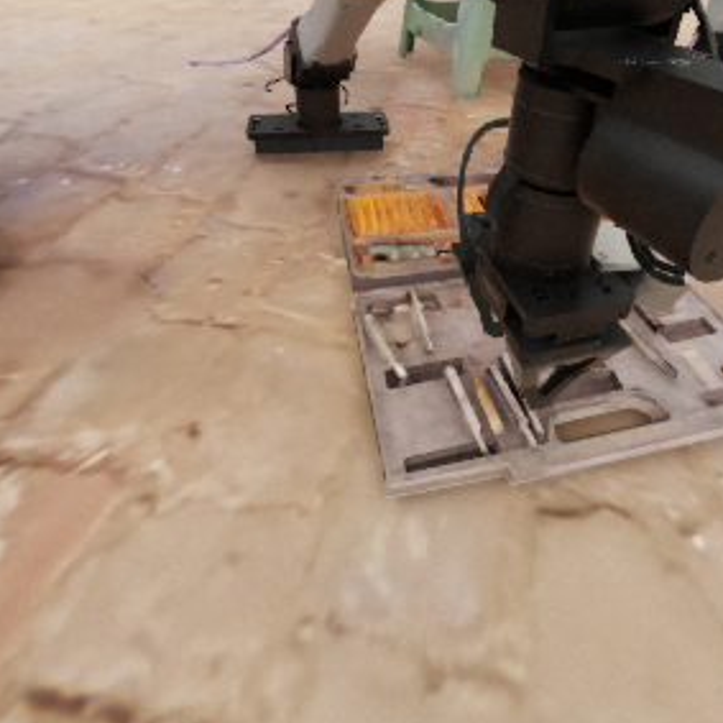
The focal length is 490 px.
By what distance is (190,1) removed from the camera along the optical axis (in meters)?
1.363

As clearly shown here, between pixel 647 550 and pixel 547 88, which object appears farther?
pixel 647 550

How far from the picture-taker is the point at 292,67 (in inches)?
21.33

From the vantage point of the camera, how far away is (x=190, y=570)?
0.351 m

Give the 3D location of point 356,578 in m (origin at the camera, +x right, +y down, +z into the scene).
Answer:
(0.005, 0.107, 0.341)

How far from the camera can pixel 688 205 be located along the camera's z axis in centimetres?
13.9

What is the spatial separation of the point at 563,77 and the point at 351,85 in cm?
83.3

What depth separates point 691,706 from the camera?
29.4cm

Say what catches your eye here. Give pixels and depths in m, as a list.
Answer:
- open grey tool tray (703, 392): 0.382 m

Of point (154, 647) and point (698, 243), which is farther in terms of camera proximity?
point (154, 647)

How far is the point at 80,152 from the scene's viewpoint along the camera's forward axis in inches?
27.17

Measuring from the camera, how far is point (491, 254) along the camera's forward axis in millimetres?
267

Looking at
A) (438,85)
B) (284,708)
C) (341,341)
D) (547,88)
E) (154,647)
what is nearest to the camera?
(547,88)

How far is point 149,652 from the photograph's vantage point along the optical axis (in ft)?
1.083

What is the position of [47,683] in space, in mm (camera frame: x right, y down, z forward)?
(-146, 136, 327)

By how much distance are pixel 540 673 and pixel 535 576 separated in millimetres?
44

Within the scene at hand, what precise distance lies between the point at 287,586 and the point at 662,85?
325mm

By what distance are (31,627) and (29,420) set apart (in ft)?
0.468
